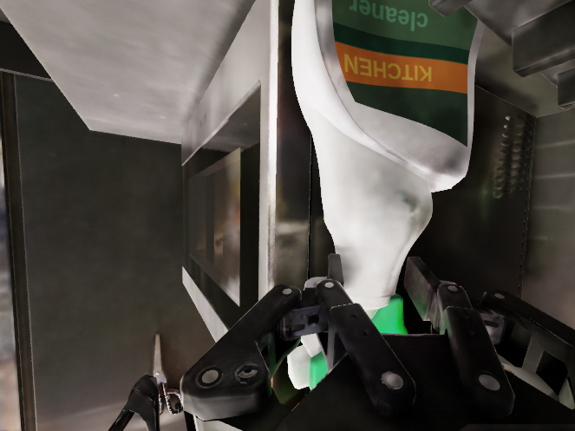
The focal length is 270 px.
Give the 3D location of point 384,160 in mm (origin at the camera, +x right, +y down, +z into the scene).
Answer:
(56, -29, 138)

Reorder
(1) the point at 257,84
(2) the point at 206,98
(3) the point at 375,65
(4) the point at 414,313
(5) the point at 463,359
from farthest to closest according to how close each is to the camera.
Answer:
(2) the point at 206,98 > (4) the point at 414,313 > (1) the point at 257,84 > (3) the point at 375,65 > (5) the point at 463,359

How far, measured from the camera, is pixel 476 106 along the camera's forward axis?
0.256 metres

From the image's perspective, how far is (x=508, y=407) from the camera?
0.051 meters

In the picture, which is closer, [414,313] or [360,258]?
[360,258]

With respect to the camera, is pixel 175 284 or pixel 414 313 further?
pixel 175 284

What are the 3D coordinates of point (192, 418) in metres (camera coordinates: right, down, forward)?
(-0.025, 0.058, 0.078)

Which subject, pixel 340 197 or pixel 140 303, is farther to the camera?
pixel 140 303

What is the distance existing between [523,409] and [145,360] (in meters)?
0.821

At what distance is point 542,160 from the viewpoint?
355 mm

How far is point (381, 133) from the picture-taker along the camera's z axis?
0.132 meters

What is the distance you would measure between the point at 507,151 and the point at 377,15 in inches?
10.61

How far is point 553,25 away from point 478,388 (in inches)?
5.27

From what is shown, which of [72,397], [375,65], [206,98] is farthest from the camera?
[72,397]

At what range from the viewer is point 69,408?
2.123ft

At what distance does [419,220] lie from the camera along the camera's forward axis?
139 millimetres

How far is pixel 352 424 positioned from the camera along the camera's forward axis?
0.188 feet

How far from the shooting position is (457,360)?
66 mm

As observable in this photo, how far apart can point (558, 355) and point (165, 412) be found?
890 mm

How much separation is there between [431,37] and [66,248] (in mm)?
753

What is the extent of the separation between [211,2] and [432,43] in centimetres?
18.4

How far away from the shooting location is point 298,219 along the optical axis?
0.594 ft

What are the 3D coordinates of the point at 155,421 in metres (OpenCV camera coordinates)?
(-0.032, 0.054, 0.073)
